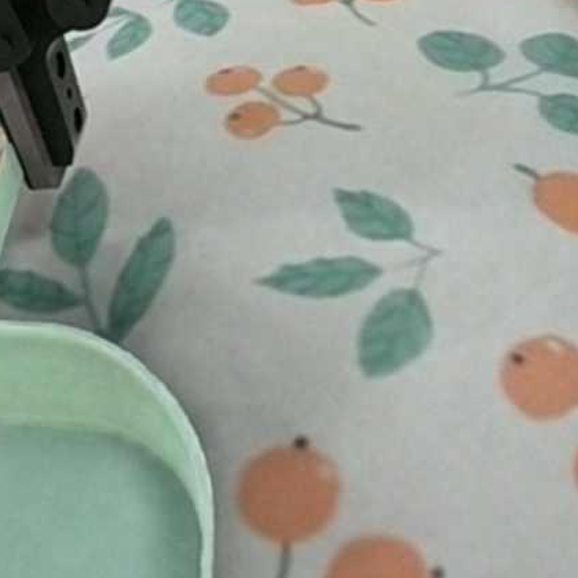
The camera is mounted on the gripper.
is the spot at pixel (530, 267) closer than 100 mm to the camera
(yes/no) no
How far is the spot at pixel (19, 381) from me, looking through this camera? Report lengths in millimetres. 121 mm
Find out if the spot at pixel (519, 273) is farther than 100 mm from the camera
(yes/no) yes
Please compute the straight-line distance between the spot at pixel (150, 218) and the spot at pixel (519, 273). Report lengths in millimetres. 99 mm
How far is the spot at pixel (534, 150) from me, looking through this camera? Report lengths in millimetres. 186 mm
